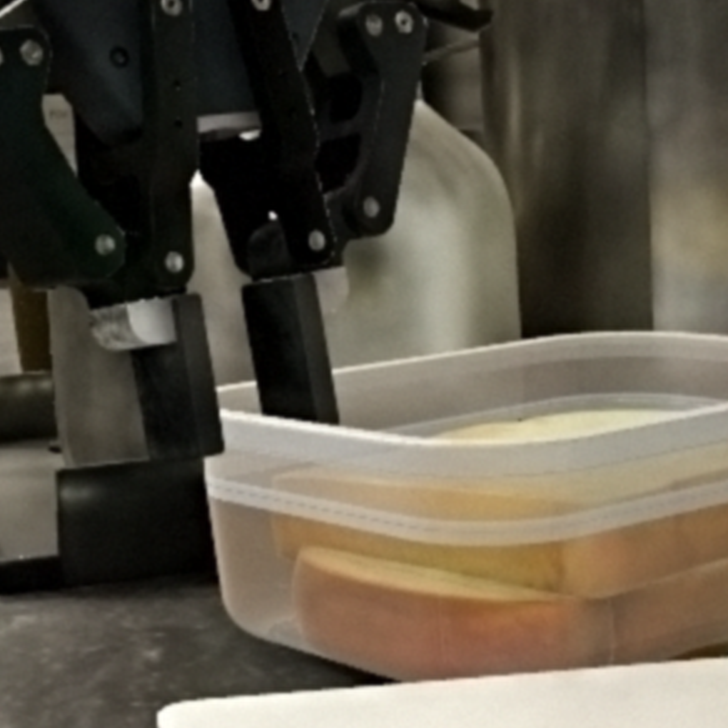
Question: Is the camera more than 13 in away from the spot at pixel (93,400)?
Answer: yes

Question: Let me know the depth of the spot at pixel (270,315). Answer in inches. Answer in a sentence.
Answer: The spot at pixel (270,315) has a depth from the camera of 19.0 in.

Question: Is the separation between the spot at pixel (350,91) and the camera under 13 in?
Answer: no

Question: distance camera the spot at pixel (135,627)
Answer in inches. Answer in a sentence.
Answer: The z-distance from the camera to the spot at pixel (135,627) is 21.2 in.

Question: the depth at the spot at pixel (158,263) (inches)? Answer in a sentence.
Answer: The camera's distance to the spot at pixel (158,263) comes out to 17.6 in.

